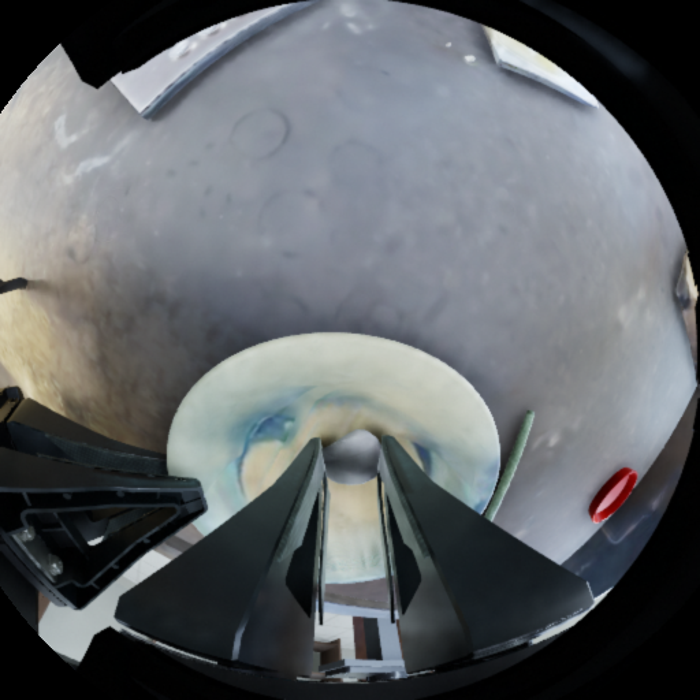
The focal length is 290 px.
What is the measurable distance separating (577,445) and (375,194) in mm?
162

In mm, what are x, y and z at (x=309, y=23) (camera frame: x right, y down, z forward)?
(-15, -123, 59)

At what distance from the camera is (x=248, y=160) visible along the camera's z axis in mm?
77

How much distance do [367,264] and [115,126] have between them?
0.121 m

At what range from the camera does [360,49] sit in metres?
0.064

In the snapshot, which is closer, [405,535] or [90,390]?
[405,535]

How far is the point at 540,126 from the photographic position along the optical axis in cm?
7.4

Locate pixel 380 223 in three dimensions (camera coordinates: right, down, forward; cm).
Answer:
(1.0, -4.0, 8.6)

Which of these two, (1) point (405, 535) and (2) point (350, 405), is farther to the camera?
(2) point (350, 405)

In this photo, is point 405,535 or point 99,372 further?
point 99,372

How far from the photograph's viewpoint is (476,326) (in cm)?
9.8

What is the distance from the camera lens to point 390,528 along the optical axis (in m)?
0.078

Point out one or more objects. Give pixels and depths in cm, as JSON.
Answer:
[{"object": "red saucer", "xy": [620, 491], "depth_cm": 14.5}, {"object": "green rod", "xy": [502, 484], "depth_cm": 11.9}]

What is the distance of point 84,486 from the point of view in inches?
2.08

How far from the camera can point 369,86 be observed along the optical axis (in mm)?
70

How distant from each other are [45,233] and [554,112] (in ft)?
0.760

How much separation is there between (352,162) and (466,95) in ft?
0.179

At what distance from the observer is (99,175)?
7.0cm
